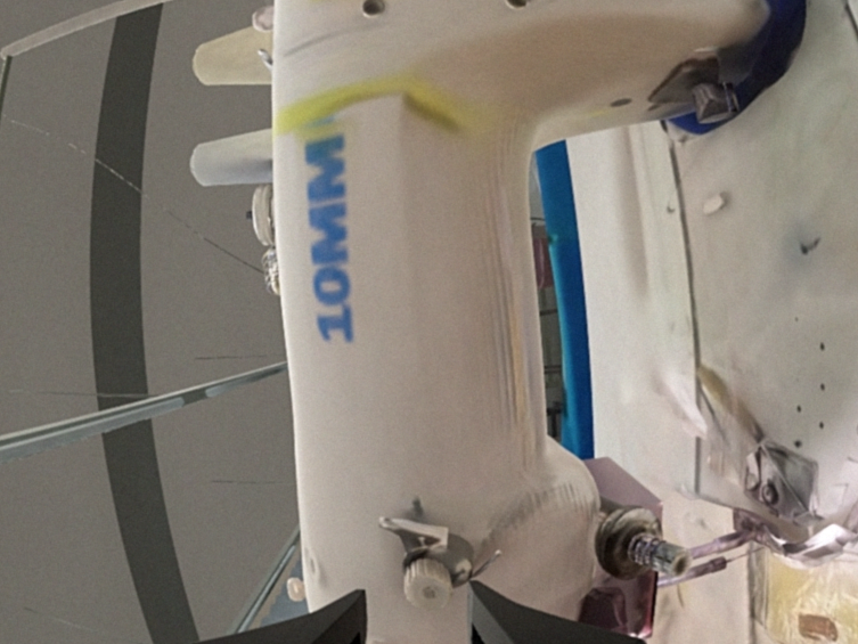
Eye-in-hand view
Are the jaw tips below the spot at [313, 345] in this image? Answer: yes
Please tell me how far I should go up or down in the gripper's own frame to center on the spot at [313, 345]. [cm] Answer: 7.4 centimetres up
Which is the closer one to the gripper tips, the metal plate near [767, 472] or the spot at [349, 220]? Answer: the spot at [349, 220]
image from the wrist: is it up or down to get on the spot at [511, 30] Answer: up
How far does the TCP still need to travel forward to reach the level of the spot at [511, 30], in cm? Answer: approx. 2.1 centimetres
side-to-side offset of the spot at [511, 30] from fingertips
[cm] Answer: 3.2 centimetres right
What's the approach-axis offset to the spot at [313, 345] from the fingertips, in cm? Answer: approx. 2.6 centimetres
